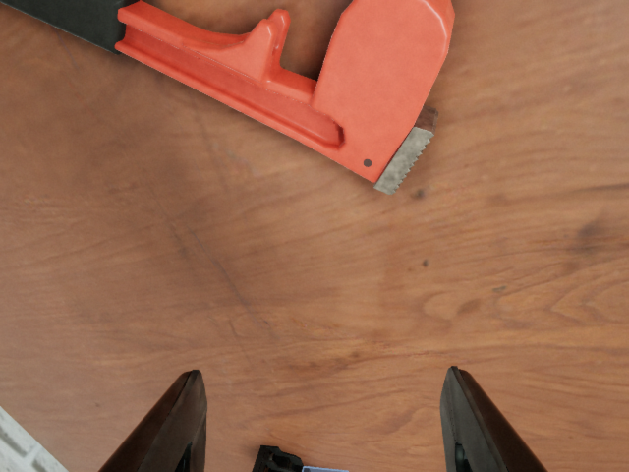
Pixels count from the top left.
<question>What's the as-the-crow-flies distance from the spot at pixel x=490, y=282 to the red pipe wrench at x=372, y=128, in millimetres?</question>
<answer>approximately 96 mm</answer>
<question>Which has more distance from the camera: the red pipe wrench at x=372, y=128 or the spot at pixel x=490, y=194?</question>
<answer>the spot at pixel x=490, y=194</answer>
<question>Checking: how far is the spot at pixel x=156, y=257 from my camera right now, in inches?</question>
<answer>approximately 9.8 in</answer>
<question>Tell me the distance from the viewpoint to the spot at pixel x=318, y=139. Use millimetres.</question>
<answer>approximately 170 mm</answer>
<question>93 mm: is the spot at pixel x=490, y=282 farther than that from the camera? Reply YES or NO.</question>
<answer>YES</answer>
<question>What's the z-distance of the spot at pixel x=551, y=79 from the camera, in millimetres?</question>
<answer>approximately 152 mm</answer>
